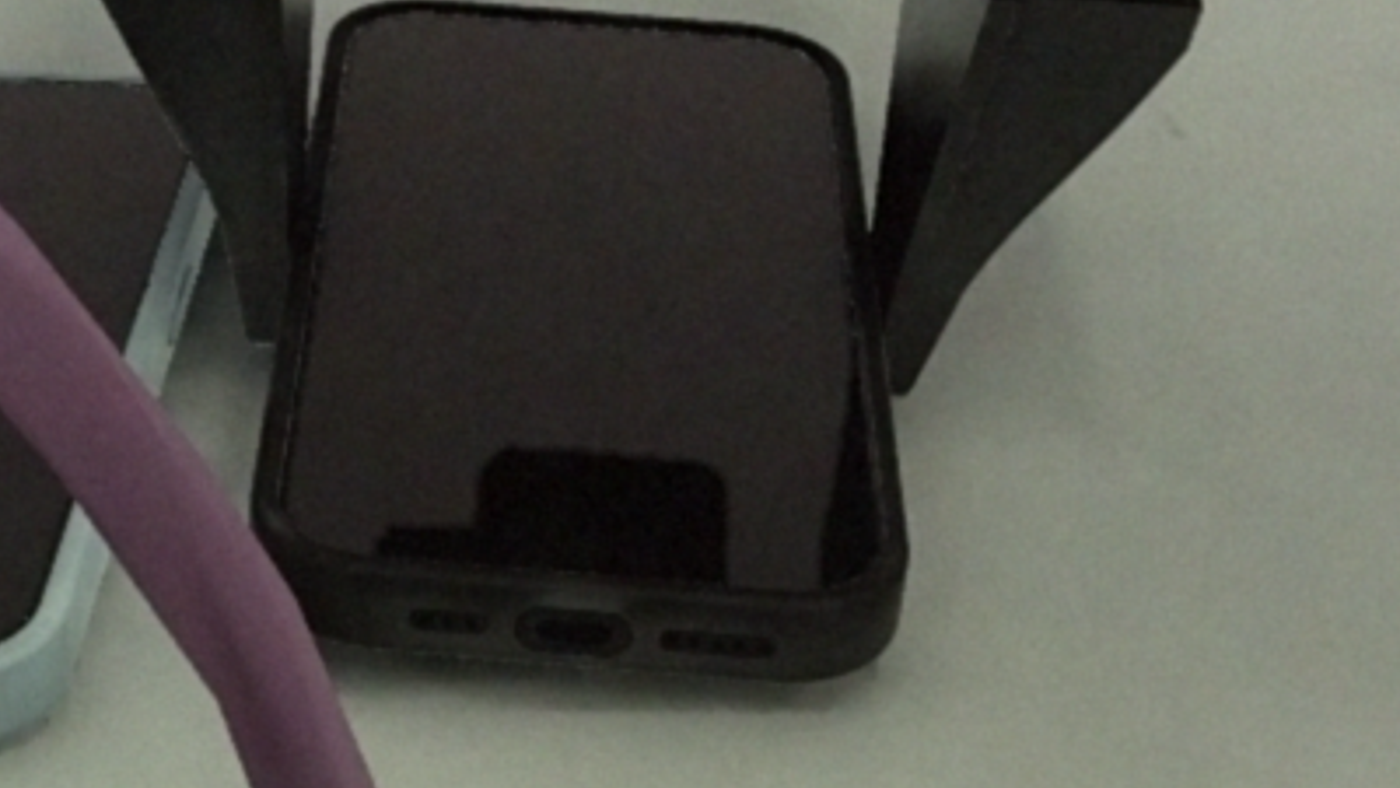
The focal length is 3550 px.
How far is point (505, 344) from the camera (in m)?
0.440
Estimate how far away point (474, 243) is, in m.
0.462
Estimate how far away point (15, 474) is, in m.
0.422
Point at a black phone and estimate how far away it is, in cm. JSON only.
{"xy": [607, 362], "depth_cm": 43.8}
